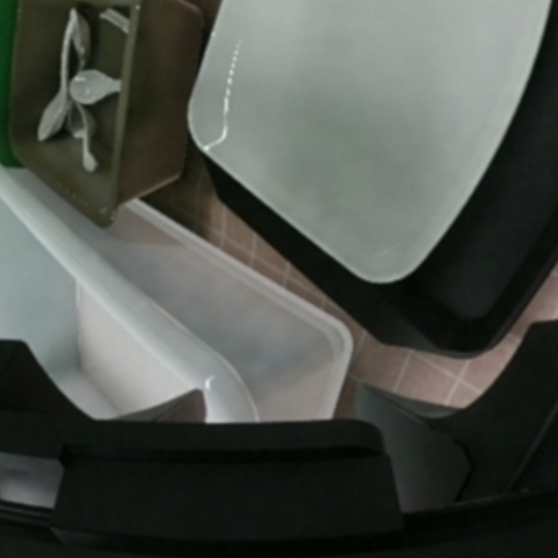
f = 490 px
- What's the z-distance of the white square plate at <355, 122> from the camera? (Unit: inches)
- Its depth is about 11.8 inches.
- What's the distance to the brown bin at <149, 96> from the camera position? (Unit: inches)
- Depth: 14.6 inches.
- distance the brown bin at <149, 96> and the white square plate at <355, 122>
(Unit: inches)
- I get 7.0 inches.
- Relative to the camera, is pixel <149, 329> nearer than the white spoon at <52, 112>? (Y/N)
- Y.
- What is the true 3D distance from pixel <149, 329> to the white spoon at <52, 112>? (Unit: inches)
- Just about 17.0 inches.
- What is the direct line distance between pixel <99, 356> and pixel <532, 154>? (Unit: inches)
- Estimated: 24.5 inches.
